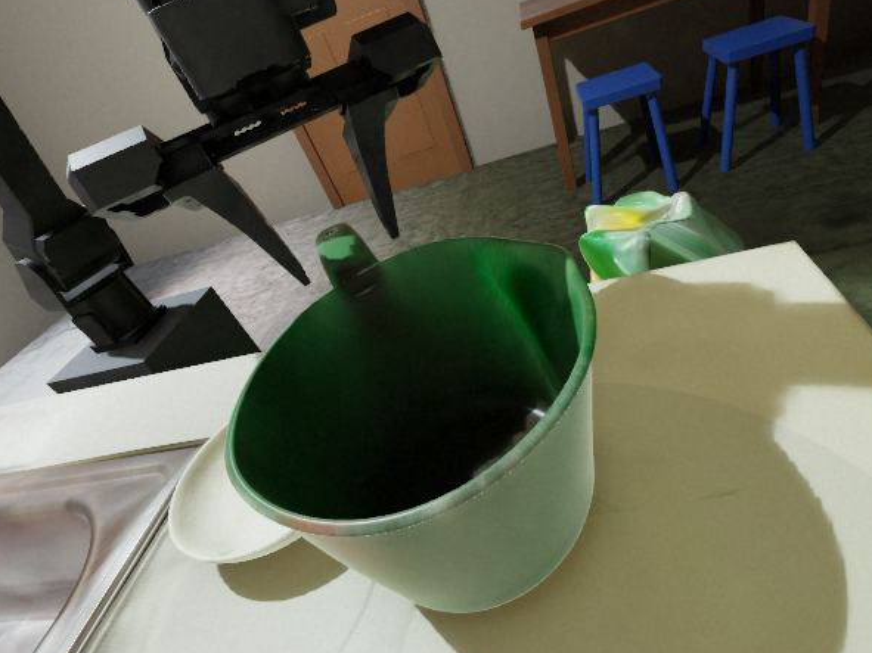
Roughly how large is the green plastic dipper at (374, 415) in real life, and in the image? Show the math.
Real size ≈ 14.1 cm
Opposite edges: (236, 403), (592, 435)
Size in pixels = √((592 - 236)² + (435 - 403)²) = 357 px
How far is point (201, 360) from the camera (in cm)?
56.6
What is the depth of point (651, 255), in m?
0.393
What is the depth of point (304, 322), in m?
0.234
